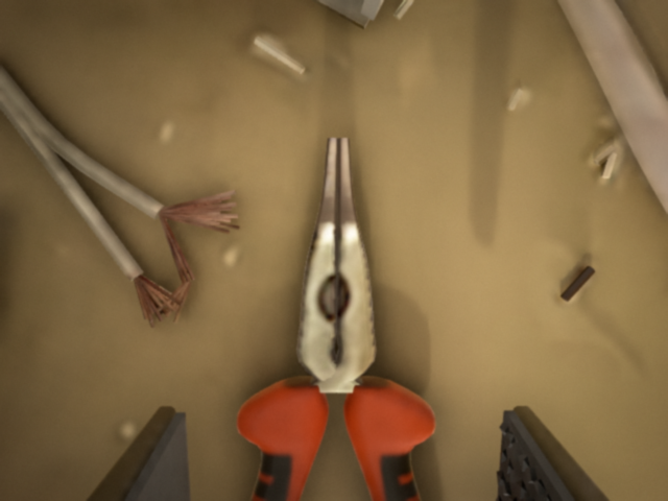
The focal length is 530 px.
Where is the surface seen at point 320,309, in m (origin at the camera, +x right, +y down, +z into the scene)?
(-0.003, 0.016, 0.140)

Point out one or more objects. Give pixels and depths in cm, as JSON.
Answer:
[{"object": "white wire", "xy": [47, 136], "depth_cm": 14.4}, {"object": "dark insulation offcut", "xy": [587, 271], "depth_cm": 14.8}]

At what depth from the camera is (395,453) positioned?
0.452ft

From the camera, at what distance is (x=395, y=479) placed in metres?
0.138

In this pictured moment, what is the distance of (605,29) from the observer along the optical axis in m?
0.141

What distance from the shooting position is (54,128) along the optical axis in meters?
0.146

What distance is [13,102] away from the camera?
14.4cm

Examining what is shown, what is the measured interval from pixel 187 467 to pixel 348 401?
0.145ft

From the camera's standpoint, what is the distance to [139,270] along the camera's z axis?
0.147 metres

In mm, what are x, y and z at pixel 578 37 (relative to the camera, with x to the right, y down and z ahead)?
(67, -59, 145)

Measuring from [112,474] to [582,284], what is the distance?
12.6 cm

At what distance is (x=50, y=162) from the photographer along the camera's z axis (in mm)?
144

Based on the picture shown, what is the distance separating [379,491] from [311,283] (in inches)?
2.24

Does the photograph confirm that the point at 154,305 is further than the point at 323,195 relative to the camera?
Yes

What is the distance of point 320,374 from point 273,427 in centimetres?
1.8

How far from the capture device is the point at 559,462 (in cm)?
9.6
